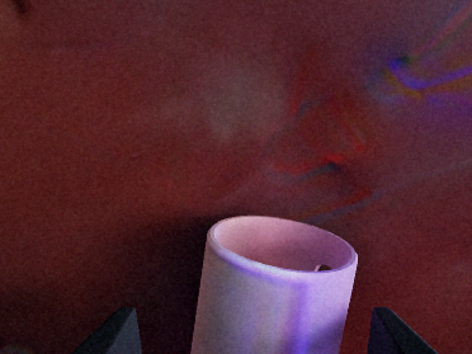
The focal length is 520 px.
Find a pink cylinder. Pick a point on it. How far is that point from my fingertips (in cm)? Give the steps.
Where the fingertips would meet: at (253, 330), depth ≈ 10.6 cm
Pink cylinder: at (269, 284), depth ≈ 9.4 cm
Ahead = object depth − fingertip depth = 9.4 − 10.6 = -1.2 cm
Right of the fingertips ≈ 0.2 cm
Down from the fingertips ≈ -1.2 cm
Total distance = √(ahead² + right² + down²) = √((-1.2)² + 0.2² + (-1.2)²) = 1.7 cm
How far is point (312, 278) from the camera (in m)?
0.094
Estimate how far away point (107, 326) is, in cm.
9.4
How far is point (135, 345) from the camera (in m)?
0.104
